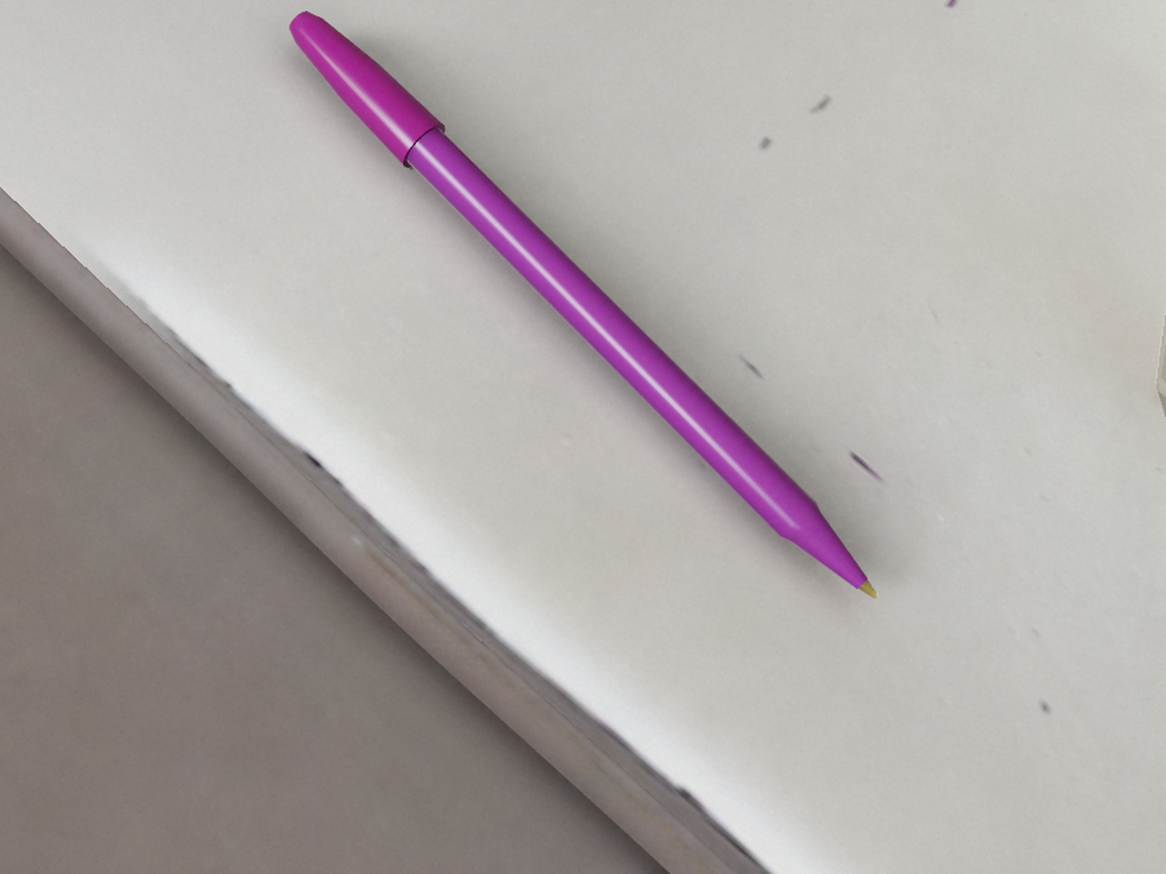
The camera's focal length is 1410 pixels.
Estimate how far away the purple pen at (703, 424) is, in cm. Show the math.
Actual span ≈ 11.4 cm
Edges: (419, 140), (876, 597)
Apparent span = √((876 − 419)² + (597 − 140)²) = 646 px
Depth = focal length × actual span ÷ apparent span = 1410 × 11.4 ÷ 646 = 24.9 cm
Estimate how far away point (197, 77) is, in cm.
25.9
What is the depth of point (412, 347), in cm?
23.8
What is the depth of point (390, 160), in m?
0.27
